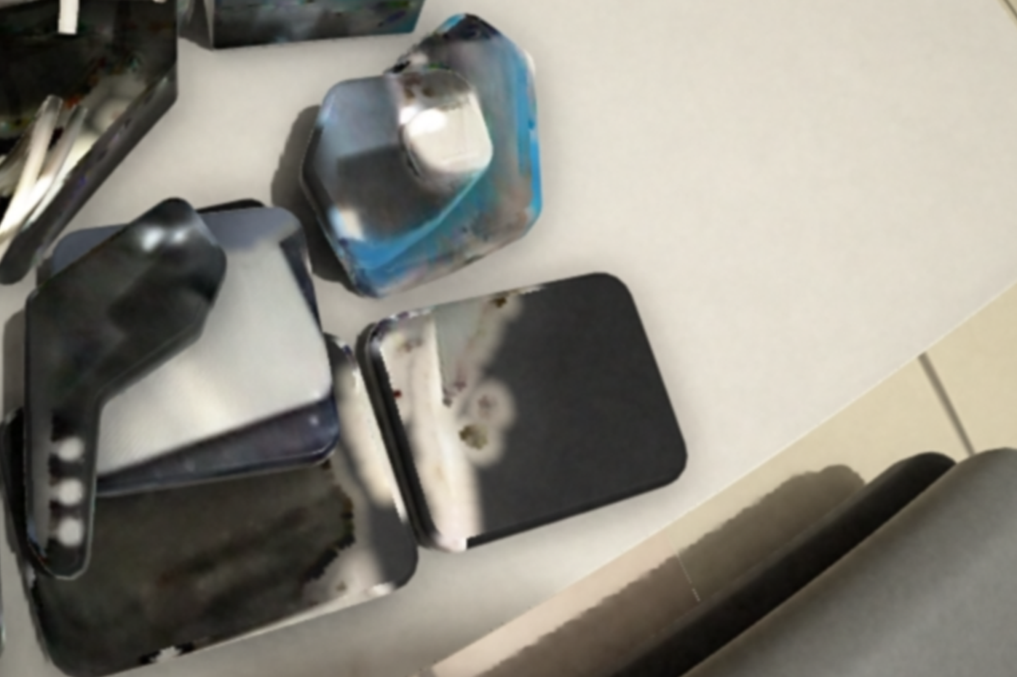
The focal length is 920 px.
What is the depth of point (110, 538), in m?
0.19
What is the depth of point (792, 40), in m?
0.32
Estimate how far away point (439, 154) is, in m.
0.23
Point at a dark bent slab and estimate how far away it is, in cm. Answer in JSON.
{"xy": [112, 312], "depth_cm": 19.3}
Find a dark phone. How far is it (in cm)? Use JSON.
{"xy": [585, 428], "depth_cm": 23.4}
